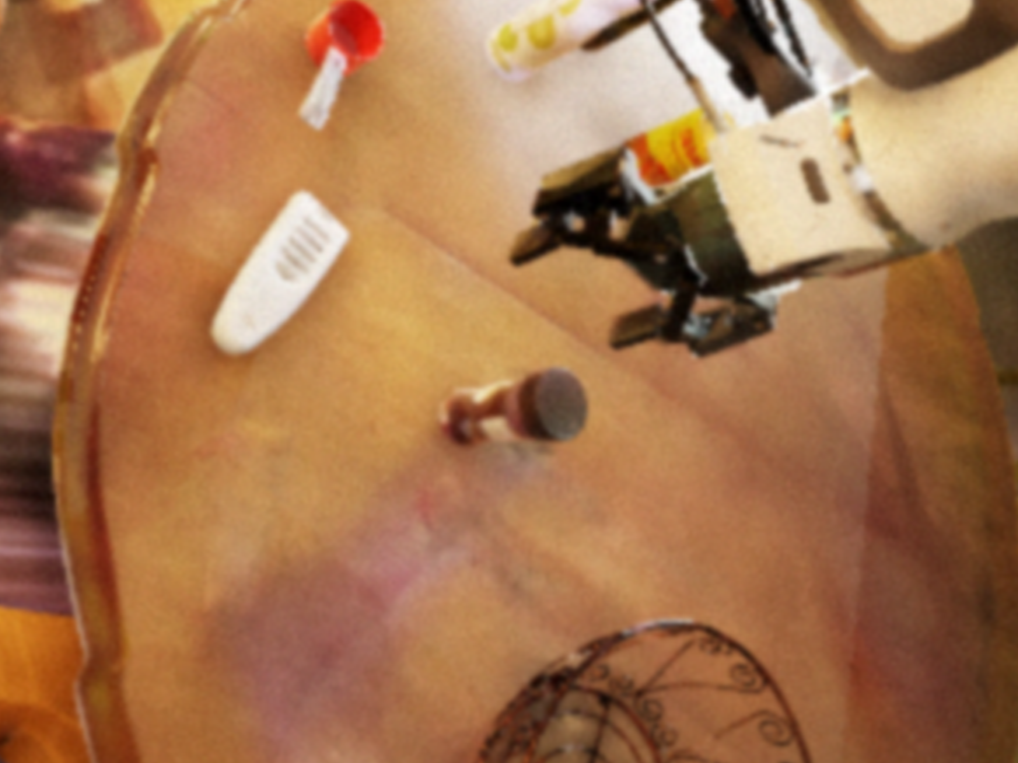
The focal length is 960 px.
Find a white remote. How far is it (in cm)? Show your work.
Location: (260, 299)
Edges: (248, 260), (303, 300)
Span in the image = sqrt((303 - 248)^2 + (300 - 260)^2) = 68 px
Actual span: about 4.7 cm
Distance from the camera = focal length * actual span / span in the image = 960 * 4.7 / 68 = 66.4 cm
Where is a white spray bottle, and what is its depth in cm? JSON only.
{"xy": [547, 29], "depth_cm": 79.5}
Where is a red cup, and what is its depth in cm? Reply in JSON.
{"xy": [358, 43], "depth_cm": 77.1}
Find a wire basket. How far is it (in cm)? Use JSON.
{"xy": [683, 624], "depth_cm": 67.2}
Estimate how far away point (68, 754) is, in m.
0.909
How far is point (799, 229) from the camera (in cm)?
40.6
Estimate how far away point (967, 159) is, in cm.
38.7
